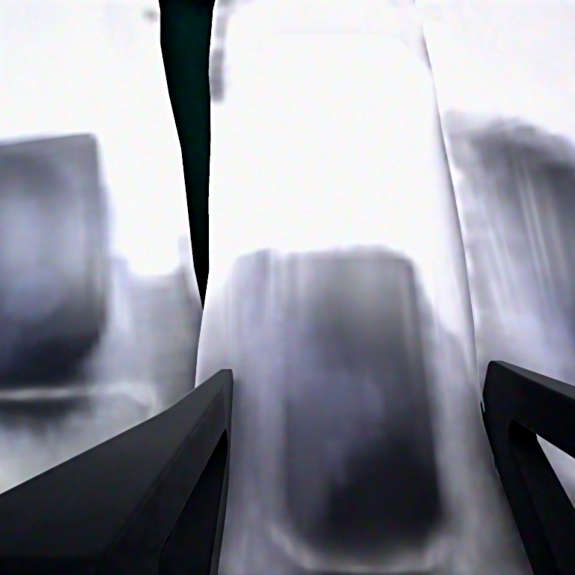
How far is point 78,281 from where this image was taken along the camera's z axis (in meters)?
0.12

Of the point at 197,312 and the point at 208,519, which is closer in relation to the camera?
the point at 208,519

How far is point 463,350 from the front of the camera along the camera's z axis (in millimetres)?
124

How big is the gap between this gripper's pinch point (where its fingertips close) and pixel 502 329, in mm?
39

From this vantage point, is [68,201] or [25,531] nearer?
[25,531]

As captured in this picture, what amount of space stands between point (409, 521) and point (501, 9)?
15.2 centimetres

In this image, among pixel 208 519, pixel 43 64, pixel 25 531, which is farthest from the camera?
pixel 43 64

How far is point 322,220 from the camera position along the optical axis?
129mm

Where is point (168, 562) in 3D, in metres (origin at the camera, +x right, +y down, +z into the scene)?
(-0.022, 0.050, 0.092)

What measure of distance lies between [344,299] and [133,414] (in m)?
0.06

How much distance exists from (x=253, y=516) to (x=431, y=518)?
0.04 m

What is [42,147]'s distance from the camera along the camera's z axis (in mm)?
138

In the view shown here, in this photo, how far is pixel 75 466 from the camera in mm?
62

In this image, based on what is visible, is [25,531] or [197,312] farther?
[197,312]

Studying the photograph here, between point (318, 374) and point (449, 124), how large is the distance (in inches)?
3.46

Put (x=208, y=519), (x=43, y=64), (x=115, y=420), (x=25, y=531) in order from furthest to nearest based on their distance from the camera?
1. (x=43, y=64)
2. (x=115, y=420)
3. (x=208, y=519)
4. (x=25, y=531)

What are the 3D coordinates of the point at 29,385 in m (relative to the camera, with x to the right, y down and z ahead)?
(-0.057, 0.022, 0.113)

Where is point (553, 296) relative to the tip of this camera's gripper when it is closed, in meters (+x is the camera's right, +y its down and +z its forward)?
(0.048, -0.022, 0.003)

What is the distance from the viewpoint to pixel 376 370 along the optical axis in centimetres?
11.4

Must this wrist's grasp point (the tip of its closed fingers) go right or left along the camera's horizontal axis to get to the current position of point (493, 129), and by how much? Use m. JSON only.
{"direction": "right", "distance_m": 0.043}

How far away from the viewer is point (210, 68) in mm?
159

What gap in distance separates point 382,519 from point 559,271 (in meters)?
0.07

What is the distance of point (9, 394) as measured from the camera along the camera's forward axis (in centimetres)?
11.2

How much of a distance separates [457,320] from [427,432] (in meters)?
0.03

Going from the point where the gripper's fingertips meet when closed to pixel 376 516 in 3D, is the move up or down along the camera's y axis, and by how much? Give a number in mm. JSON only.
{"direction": "down", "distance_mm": 22}

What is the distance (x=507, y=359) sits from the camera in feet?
0.40

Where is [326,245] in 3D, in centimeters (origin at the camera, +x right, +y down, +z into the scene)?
(1.0, -1.0, 12.6)
